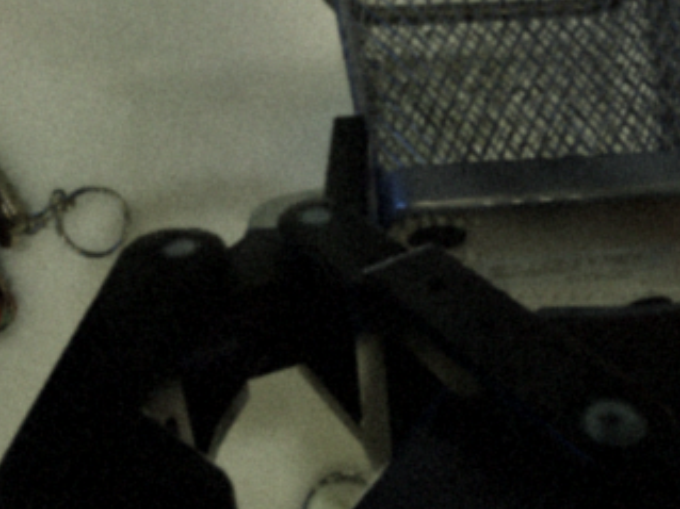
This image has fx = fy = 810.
**Camera distance of the tipped mesh bin at (649, 231)?**
13.6cm

**which is nearer, the surface at (111, 329) or the surface at (203, 1)**
the surface at (111, 329)

**For the log: distance between the surface at (521, 499) and the surface at (203, 1)?**
25.2cm

**So how far away from us is the surface at (585, 50) in this picture?**
13.3cm

**Estimate the distance between the camera and the surface at (241, 152).**
29.6cm

**From the camera's point of view, which is nearer: the surface at (521, 499) or the surface at (250, 160)?**
the surface at (521, 499)

